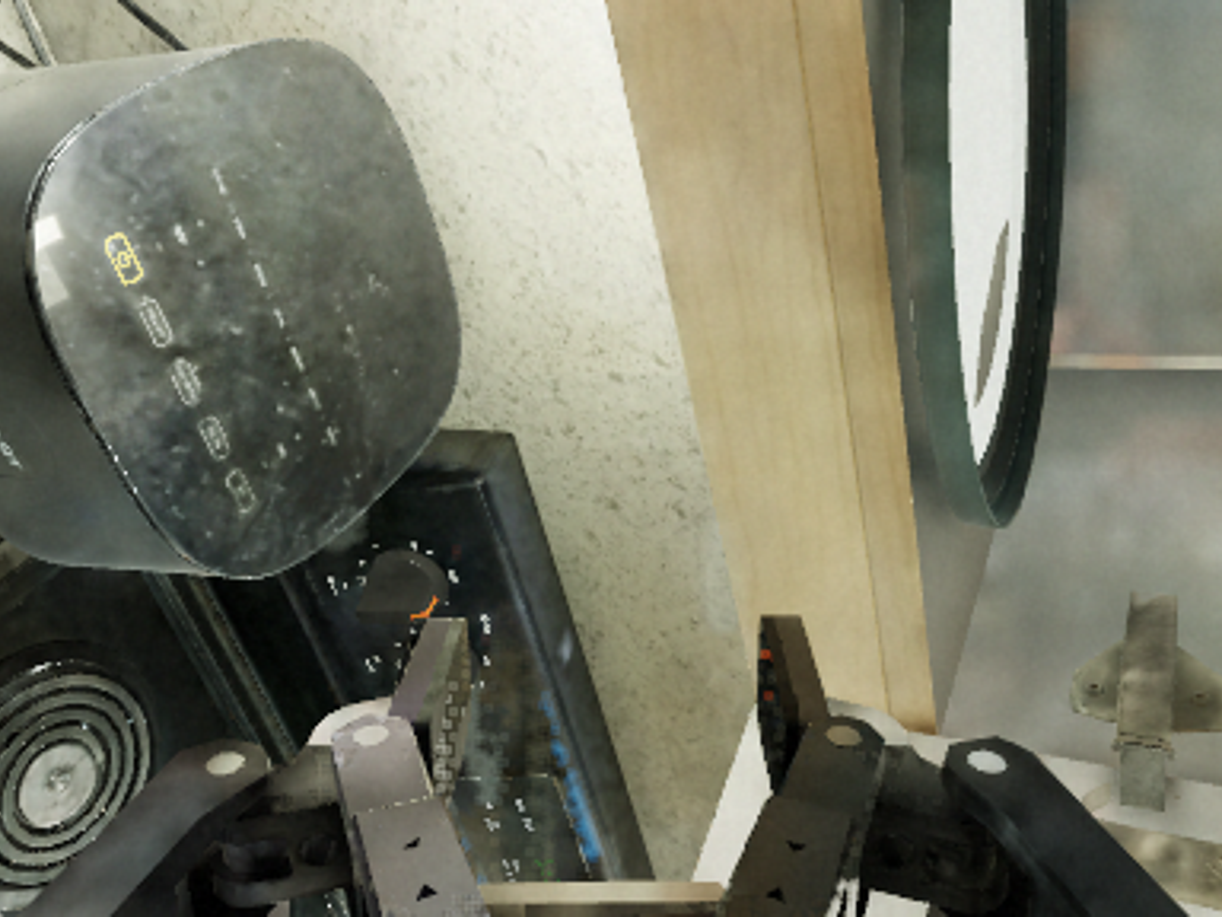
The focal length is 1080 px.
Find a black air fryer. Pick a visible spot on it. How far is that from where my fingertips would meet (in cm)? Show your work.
Where the fingertips would meet: at (614, 650), depth ≈ 20.3 cm
Black air fryer: at (186, 409), depth ≈ 52.2 cm
Forward = object depth - fingertip depth = 52.2 - 20.3 = 31.9 cm
Right of the fingertips ≈ -21.3 cm
Down from the fingertips ≈ -6.0 cm
Distance = sqrt(forward^2 + right^2 + down^2) = sqrt(31.9^2 + (-21.3)^2 + (-6.0)^2) = 38.8 cm
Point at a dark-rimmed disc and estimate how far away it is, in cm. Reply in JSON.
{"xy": [956, 138], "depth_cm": 35.1}
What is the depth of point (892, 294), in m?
0.294
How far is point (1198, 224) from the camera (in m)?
0.517
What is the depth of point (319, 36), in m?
0.659
